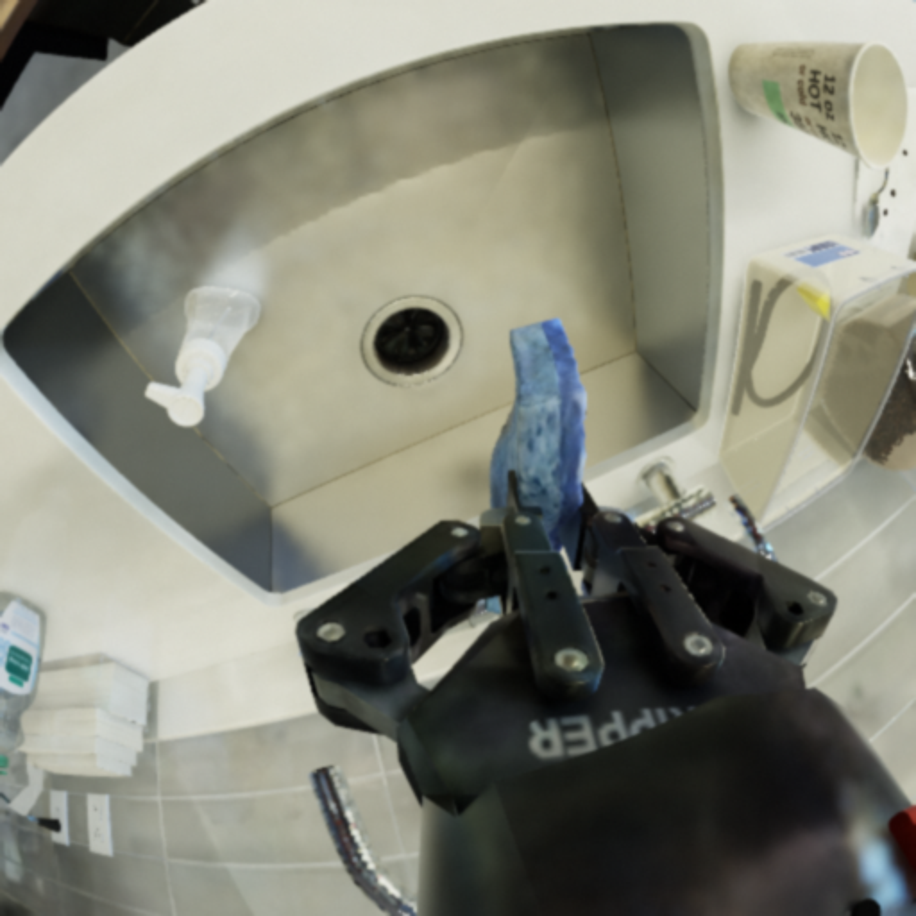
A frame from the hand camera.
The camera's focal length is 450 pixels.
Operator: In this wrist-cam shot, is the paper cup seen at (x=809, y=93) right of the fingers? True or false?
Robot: True
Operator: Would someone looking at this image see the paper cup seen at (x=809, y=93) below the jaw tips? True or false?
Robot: False.
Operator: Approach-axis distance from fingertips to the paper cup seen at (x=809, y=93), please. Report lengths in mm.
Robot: Along the gripper's pointing direction, the paper cup seen at (x=809, y=93) lies ahead of the fingertips by 54 mm.
